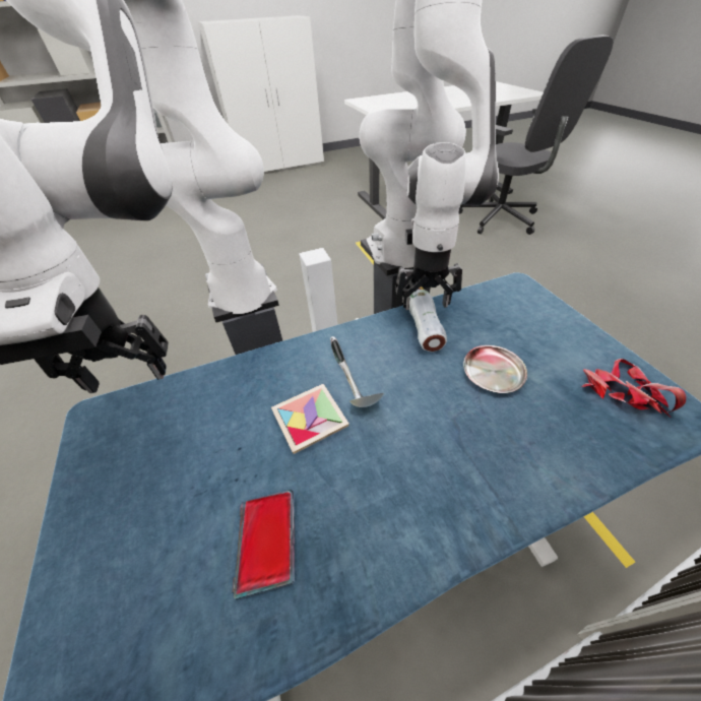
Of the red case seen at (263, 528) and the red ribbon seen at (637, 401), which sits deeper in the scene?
The more distant is the red ribbon.
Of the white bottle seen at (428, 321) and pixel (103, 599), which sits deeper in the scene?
The more distant is the white bottle seen at (428, 321).
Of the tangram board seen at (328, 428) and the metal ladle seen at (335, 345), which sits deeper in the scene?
The more distant is the metal ladle.
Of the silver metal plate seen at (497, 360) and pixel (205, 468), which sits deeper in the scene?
The more distant is the silver metal plate seen at (497, 360).
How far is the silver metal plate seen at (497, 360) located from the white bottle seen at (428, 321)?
Roughly 7.0 inches.
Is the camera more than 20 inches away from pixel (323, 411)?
yes
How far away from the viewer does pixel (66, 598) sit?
About 20.2 inches.
